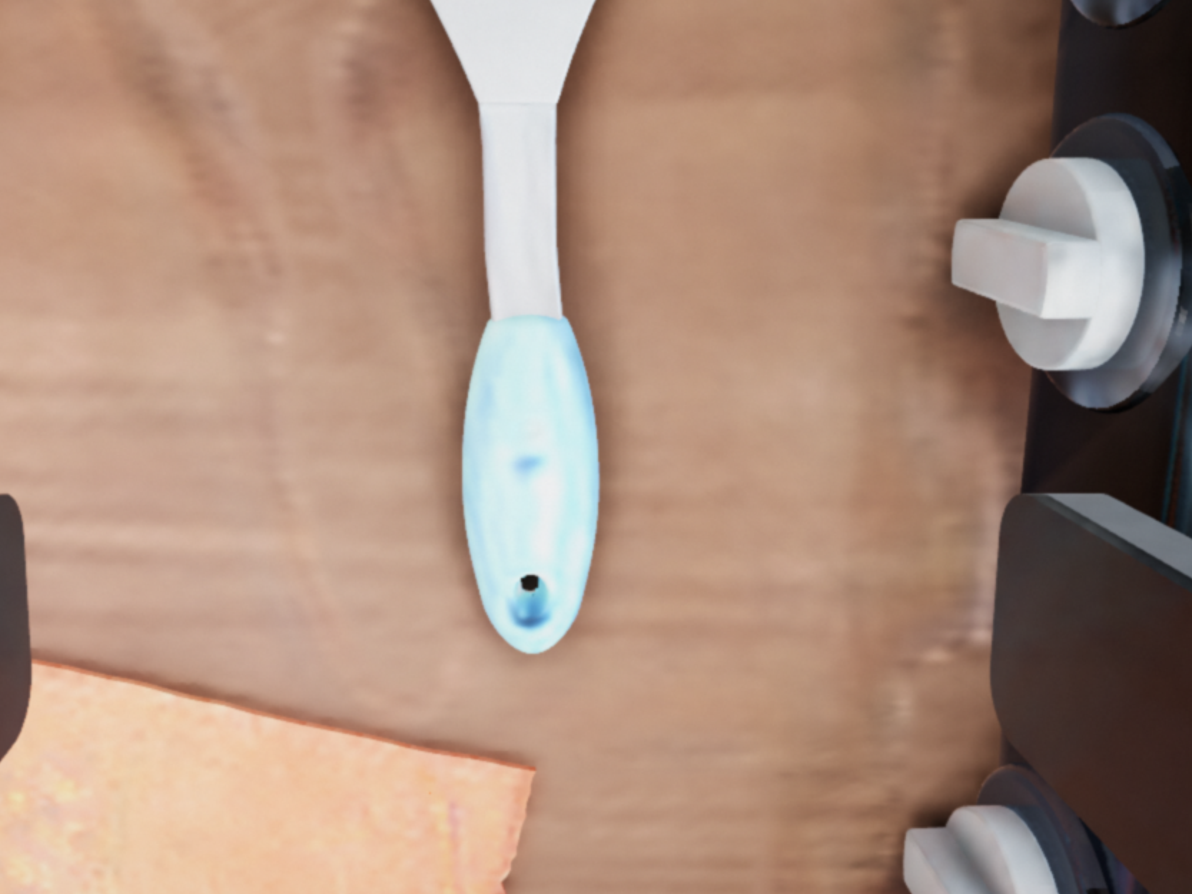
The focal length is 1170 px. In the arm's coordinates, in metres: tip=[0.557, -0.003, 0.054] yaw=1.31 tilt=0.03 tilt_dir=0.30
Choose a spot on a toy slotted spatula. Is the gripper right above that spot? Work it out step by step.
Toy slotted spatula: at (517, 428)
Where the gripper would land: (488, 430)
Gap right in the image ≈ 0.004 m
Gap up in the image ≈ 0.001 m
Image right, in the arm's axes = (cos(yaw), sin(yaw)) = (cos(1.31), sin(1.31)) = (0.258, 0.966)
Image up, in the arm's axes = (-sin(yaw), cos(yaw)) = (-0.966, 0.258)
Move = gap right * image right + gap up * image up = 0.004 * (0.258, 0.966) + 0.001 * (-0.966, 0.258) = (0.000, 0.004) m
New position = tip + move = (0.557, -0.003) + (0.000, 0.004) = (0.557, 0.001) m
Distance to move = sqrt(0.000^2 + 0.004^2) = 0.004 m
Lined up (within 0.02 m)? 0.004 < 0.02, so yes
